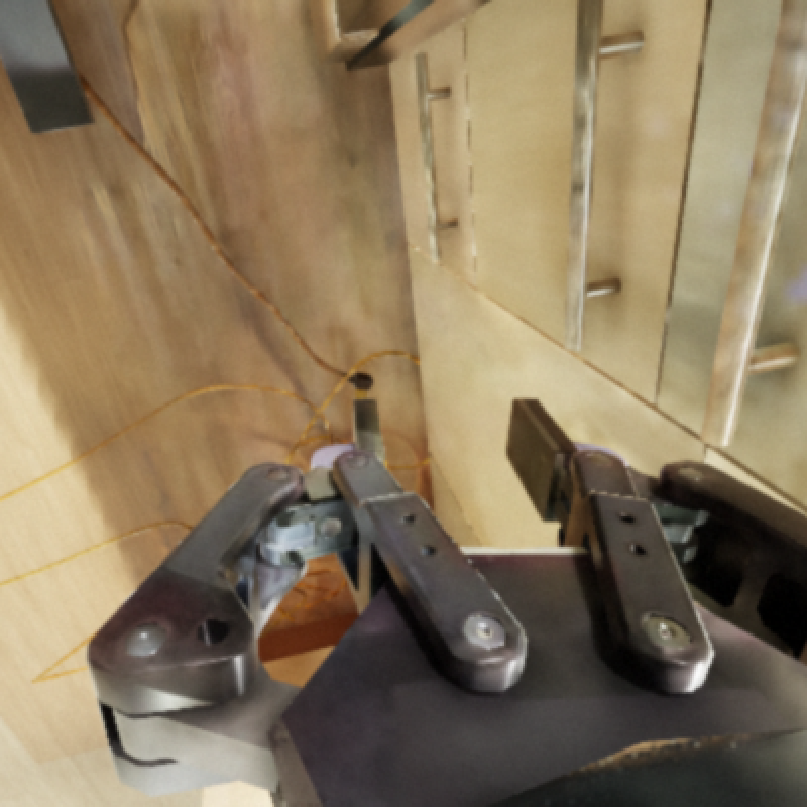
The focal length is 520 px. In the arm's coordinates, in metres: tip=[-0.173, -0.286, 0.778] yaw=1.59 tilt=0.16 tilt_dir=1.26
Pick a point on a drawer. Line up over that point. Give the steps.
Drawer: at (557, 220)
Going straight down, the gripper lands at: (293, 197)
Gap right in the image ≈ 0.159 m
Gap up in the image ≈ 0.033 m, ignoring height (the point only appears below the landing spot because of the viewpoint)
Image right, in the arm's axes = (cos(yaw), sin(yaw)) = (cos(1.59), sin(1.59)) = (-0.019, 1.000)
Image up, in the arm's axes = (-sin(yaw), cos(yaw)) = (-1.000, -0.019)
Move = gap right × image right + gap up × image up = 0.159 × (-0.019, 1.000) + 0.033 × (-1.000, -0.019) = (-0.036, 0.158) m
New position = tip + move = (-0.173, -0.286) + (-0.036, 0.158) = (-0.209, -0.128) m
Distance to move = √((-0.036)² + 0.158²) = 0.162 m
Lined up to begin with (within 0.02 m)? 0.162 ≥ 0.02, so no
